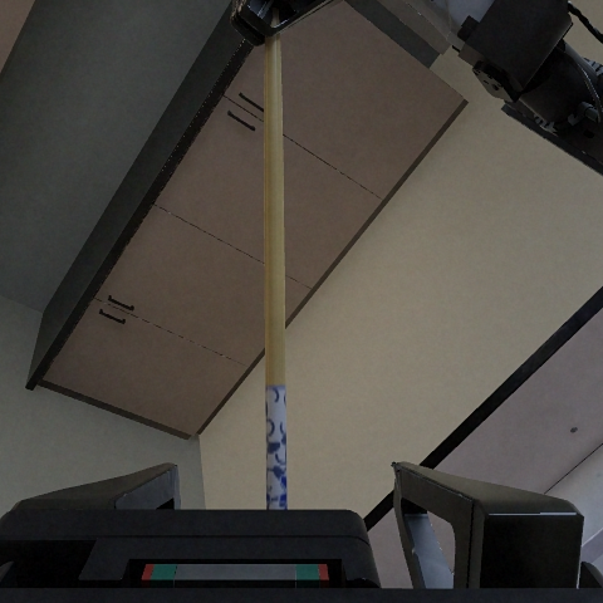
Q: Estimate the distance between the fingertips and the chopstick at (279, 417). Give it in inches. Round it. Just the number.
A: 1
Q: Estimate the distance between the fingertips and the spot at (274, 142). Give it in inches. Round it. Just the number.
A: 5
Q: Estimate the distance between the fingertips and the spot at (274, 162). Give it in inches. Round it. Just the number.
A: 4
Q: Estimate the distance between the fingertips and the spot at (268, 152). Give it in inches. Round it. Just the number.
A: 4
